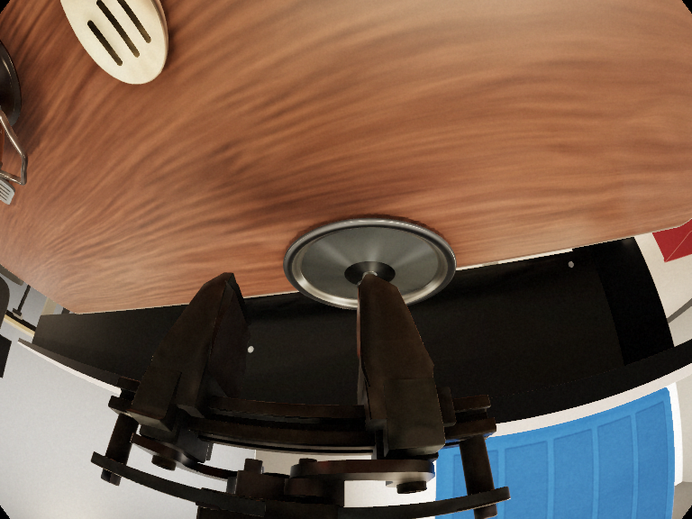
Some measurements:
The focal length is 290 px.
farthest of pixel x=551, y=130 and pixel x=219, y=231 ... Pixel x=219, y=231
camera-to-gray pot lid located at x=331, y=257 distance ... 0.16 meters
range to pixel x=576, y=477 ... 0.09 meters
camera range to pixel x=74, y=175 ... 0.10 meters
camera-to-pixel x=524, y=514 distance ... 0.09 meters
